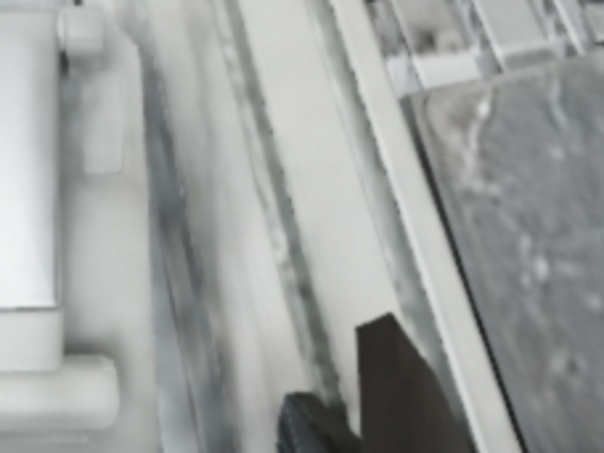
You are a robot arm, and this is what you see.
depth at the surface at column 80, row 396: 9.7 cm
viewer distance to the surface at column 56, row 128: 10.0 cm
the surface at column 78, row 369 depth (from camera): 9.9 cm
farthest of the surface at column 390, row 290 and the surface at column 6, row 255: The surface at column 390, row 290
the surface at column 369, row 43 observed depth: 17.3 cm
